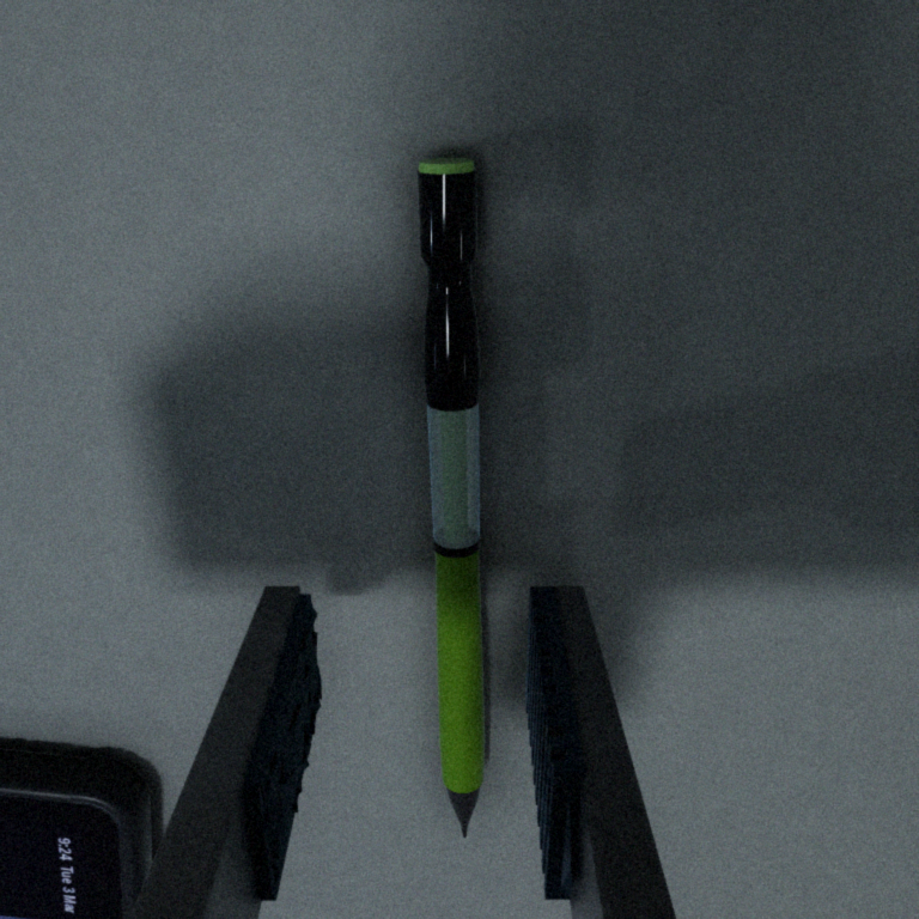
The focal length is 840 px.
Q: If the jaws kept going straight ahead, would they pass within 5cm of the green writing utensil? (Y/N)
A: Y
Q: How far do the arm's fingertips sit from the surface at <723, 434>?
A: 6.7cm
Q: How far must the arm move sideways so the gripper is aligned with the surface at <7, 786>?
A: 9.2cm to the left
Q: How much should the hand move in the plane normal to the approach direction to point right at the surface at <426, 24>?
A: 0.1cm to the right; 9.6cm up
Q: What is the remaining forward travel for the fingers to reach the green writing utensil?
A: 1.7cm
Q: What is the distance between the camera and the surface at <426, 24>?
A: 12.7cm
Q: Distance from the jaw tips to the surface at <7, 786> along the approach axis?
A: 1.5cm
